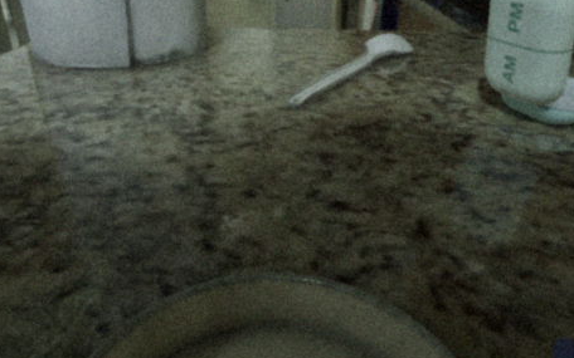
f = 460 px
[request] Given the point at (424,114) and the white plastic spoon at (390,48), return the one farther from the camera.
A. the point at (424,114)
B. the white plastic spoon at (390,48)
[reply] B
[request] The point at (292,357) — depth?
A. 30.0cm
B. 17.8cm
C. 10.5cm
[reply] C
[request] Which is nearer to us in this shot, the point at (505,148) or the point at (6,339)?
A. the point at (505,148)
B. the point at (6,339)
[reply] B
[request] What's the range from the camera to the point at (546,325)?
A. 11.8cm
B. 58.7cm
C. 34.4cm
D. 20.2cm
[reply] A
